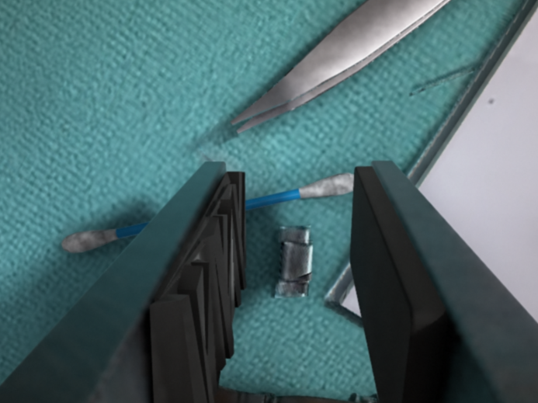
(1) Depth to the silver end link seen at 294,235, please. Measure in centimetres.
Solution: ~11.6 cm
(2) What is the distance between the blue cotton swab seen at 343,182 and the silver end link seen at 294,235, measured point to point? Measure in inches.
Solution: ~0.7 in
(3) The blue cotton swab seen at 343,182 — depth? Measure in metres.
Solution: ~0.112 m
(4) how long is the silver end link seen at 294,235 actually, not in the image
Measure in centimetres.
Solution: ~1.8 cm
